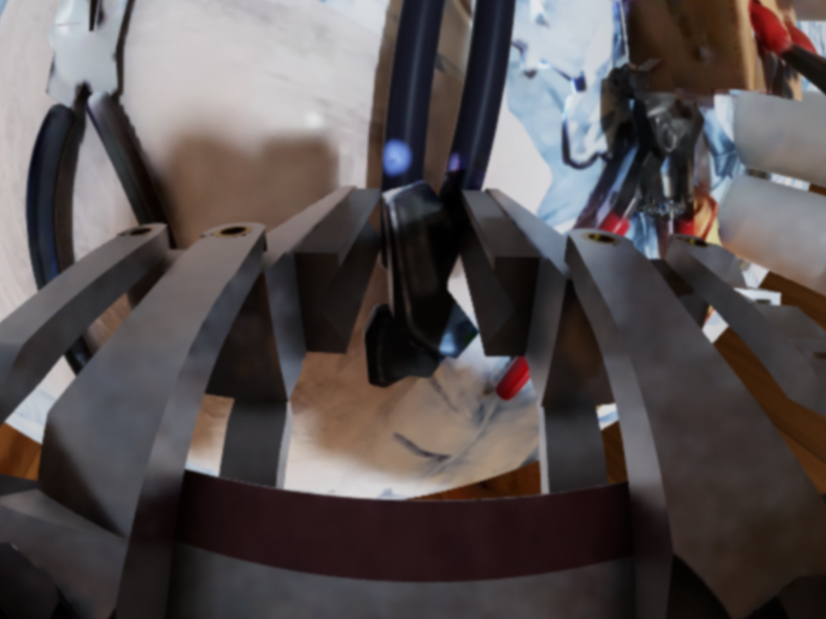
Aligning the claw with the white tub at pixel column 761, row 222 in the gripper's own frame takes 246 millimeters to the right and 17 millimeters down.
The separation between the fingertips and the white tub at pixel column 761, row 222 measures 261 millimeters.
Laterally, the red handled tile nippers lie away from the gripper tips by 117 millimeters to the right.
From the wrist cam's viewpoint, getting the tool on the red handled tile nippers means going up.
